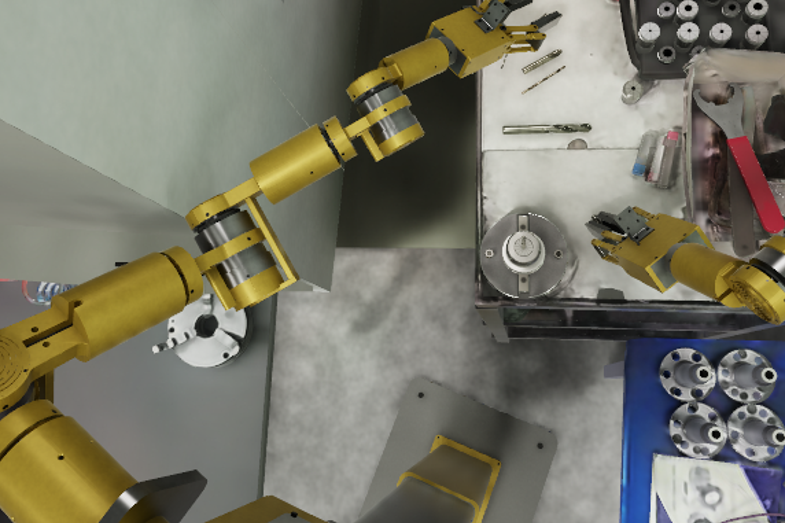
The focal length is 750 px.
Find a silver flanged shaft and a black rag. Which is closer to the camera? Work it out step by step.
Silver flanged shaft: pixel (711, 439), depth ≈ 121.2 cm
Black rag: pixel (778, 126), depth ≈ 109.8 cm
Comparison: 109.8 < 121.2
Closer to the camera: black rag
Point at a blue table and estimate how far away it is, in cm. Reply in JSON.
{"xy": [647, 434], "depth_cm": 135.4}
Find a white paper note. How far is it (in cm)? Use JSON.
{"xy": [699, 501], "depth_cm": 130.4}
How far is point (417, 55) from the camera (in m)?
1.008
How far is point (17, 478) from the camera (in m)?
0.717
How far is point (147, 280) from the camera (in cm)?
86.0
